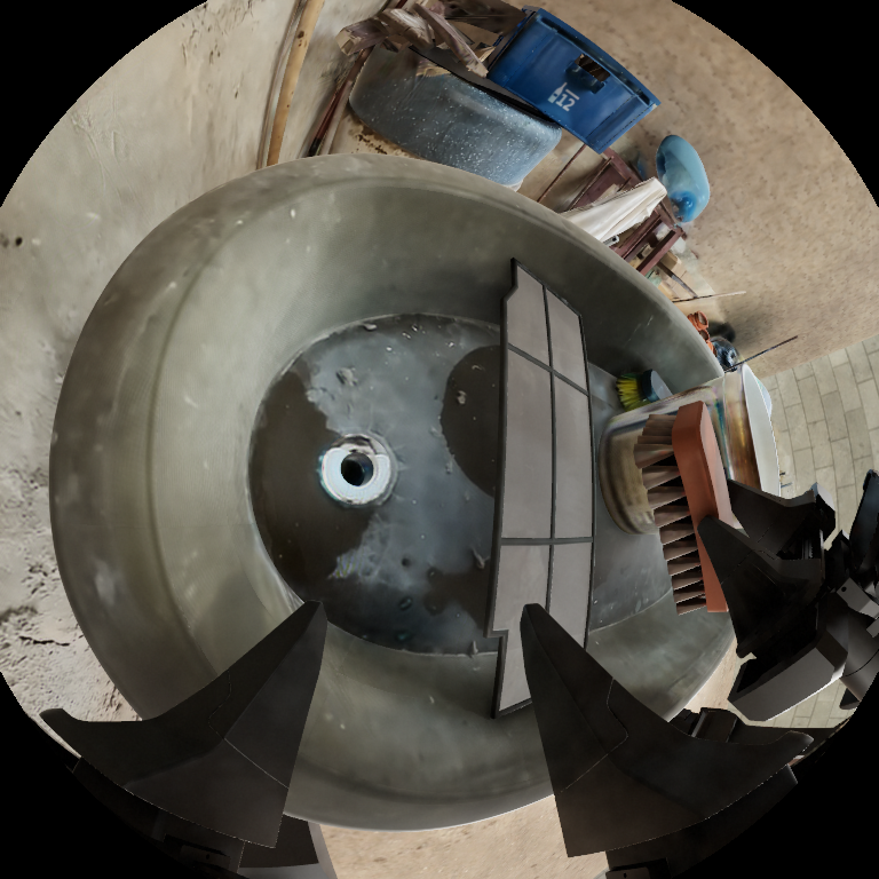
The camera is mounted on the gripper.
From the wrist camera, does the brown wooden scrub brush @ (671, 450) show up left or right of the gripper?
A. left
B. right
Answer: B.
Estimate how much forward motion is left before the fingertips draw level with the brown wooden scrub brush @ (671, 450).
A. 3.2 centimeters
B. 4.9 centimeters
C. 7.6 centimeters
Answer: C.
Distance from the end of the fingers to the flat grey panel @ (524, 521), please.
A. 49.9 centimeters
B. 28.6 centimeters
C. 16.4 centimeters
Answer: C.
Relative to where the hand is now, is the spot at (773, 560) left or right?
A. right
B. left
Answer: A.
how much distance between gripper fingers and the spot at (722, 552)
A. 15.9 centimeters
B. 8.1 centimeters
Answer: A.
